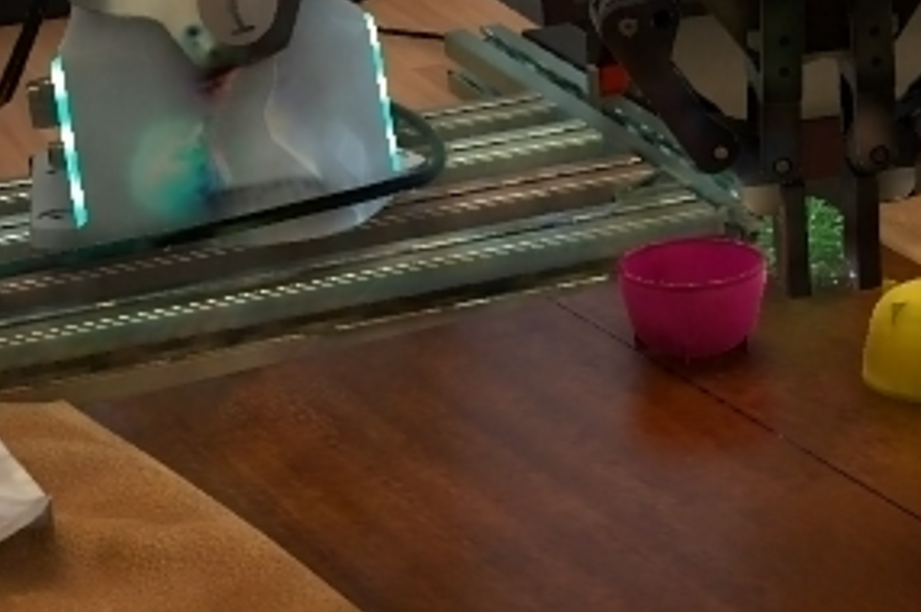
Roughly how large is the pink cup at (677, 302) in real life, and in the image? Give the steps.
Physical size ≈ 5.3 cm
Edges: (624, 302), (759, 302)
Size in the image = 759 - 624 = 135 px
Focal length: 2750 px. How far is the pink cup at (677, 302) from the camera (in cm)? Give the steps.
Distance from the camera = focal length × physical size / size in the image = 2750 × 5.3 / 135 = 108.0 cm
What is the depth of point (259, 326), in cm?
123.4
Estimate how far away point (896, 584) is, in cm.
89.2
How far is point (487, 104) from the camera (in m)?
1.484
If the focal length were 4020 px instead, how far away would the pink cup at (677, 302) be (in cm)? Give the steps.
Distance from the camera = focal length × physical size / size in the image = 4020 × 5.3 / 135 = 157.8 cm
